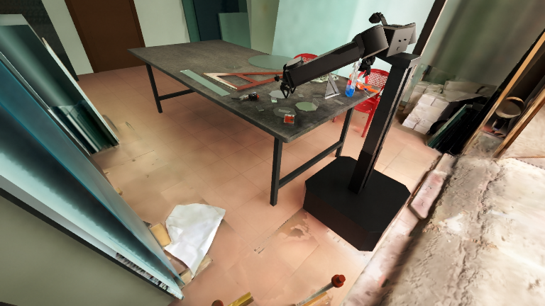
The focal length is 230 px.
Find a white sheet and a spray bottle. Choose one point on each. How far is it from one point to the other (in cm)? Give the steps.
White sheet: pixel (198, 228), depth ≈ 160.7 cm
Spray bottle: pixel (350, 83), depth ≈ 167.7 cm
Offset across the image ≈ 152.6 cm
Depth offset = 167.7 - 160.7 = 7.0 cm
Total distance = √(offset across the image² + depth offset²) = √(152.6² + 7.0²) = 152.8 cm
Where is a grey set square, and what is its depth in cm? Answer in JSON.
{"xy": [328, 90], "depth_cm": 166.6}
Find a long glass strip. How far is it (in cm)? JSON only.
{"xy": [211, 85], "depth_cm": 176.2}
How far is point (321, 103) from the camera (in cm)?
160.3
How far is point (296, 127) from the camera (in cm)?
130.6
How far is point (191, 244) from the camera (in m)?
1.50
